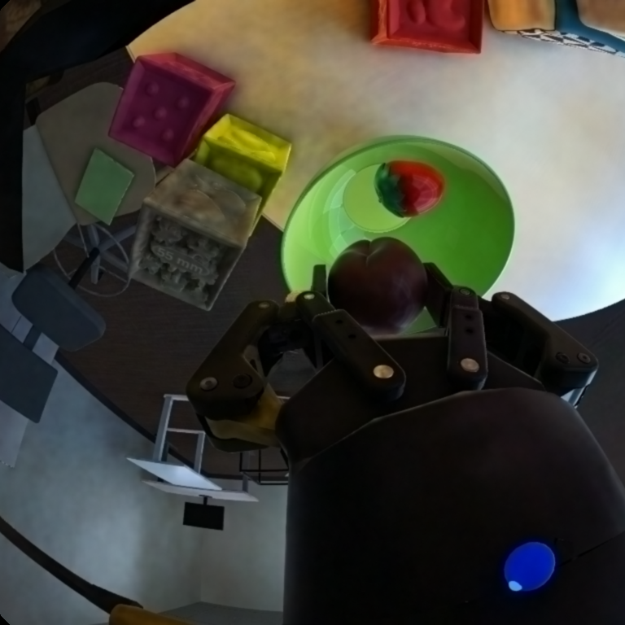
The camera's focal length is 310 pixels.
**How far is the yellow-green block at pixel (242, 164) from where the fingertips are?**
about 104 millimetres

**Find the gripper-frame vertical offset from the pointing axis to the red strawberry.**
47 millimetres up

**In the gripper's frame of reference, is the magenta block at pixel (157, 112) up or down from the jaws' axis, and how much?**
104 millimetres up

**Determine the axial distance between the fingertips and the magenta block at pixel (157, 112).**
about 10 millimetres

